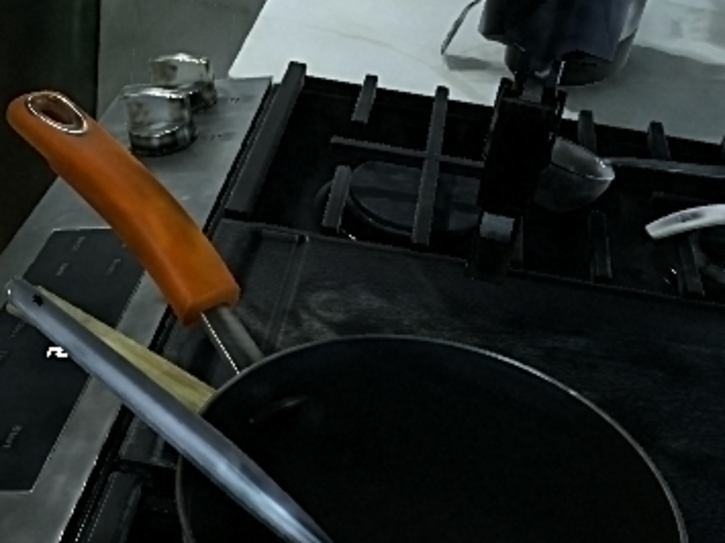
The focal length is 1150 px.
The z-distance from the camera to pixel [436, 537] is 499 mm.
Pixel [333, 501] and the stove grate at [239, 194] sit about 313 mm from each other.
Measured from the camera, the stove grate at [239, 194] is 756 mm away.
Of pixel [62, 511] and pixel [119, 280], the lower depth value goes to pixel [62, 511].
The estimated depth of pixel [170, 531] from the camera is 569 mm.
